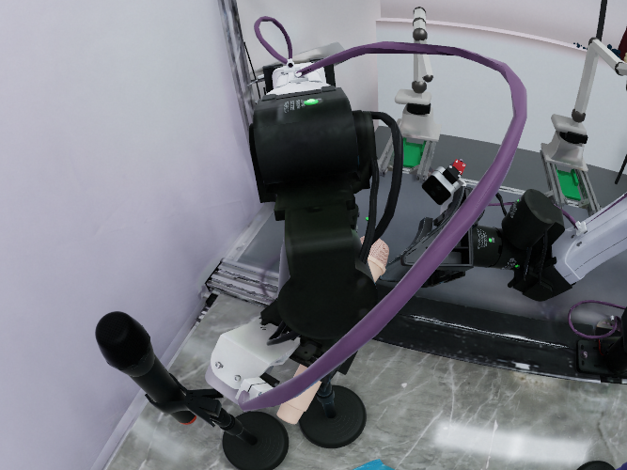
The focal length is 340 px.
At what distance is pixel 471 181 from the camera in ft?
3.02

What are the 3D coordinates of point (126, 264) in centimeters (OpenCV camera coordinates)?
(-34.0, 5.5, 56.1)

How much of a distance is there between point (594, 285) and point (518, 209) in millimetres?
474

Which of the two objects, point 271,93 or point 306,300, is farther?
point 271,93

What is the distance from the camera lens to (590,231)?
1.116 ft

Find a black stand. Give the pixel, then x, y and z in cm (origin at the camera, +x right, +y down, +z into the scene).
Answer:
[246, 432], at (-10.0, 29.2, 44.5)

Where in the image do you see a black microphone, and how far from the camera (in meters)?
[115, 344], 0.241 meters

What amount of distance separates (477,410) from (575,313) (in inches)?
12.43

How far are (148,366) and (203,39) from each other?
605 millimetres

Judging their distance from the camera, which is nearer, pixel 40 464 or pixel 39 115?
pixel 39 115

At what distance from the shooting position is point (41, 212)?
38.6cm

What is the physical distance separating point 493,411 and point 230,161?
0.76 m

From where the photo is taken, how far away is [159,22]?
481 millimetres

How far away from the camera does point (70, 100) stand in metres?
0.38

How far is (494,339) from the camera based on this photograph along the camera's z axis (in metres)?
0.57

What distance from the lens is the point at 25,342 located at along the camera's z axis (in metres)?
0.38

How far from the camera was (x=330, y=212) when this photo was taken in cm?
20.1

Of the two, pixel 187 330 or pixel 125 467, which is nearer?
pixel 125 467

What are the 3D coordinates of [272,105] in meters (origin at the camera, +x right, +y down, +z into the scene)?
(-0.029, -0.090, 0.229)
